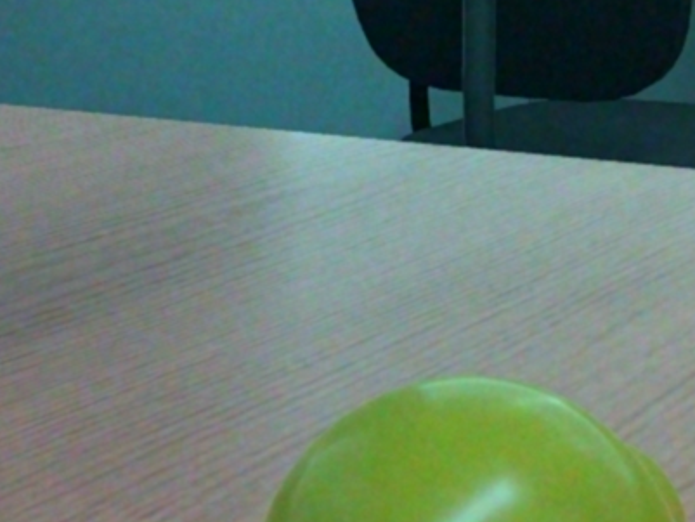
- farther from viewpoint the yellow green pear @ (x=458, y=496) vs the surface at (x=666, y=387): The surface at (x=666, y=387).
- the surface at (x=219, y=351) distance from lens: 500 mm.
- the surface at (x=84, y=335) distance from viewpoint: 520 mm.
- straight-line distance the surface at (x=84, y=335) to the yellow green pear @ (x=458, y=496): 295 mm.
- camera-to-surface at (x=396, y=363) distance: 482 mm.
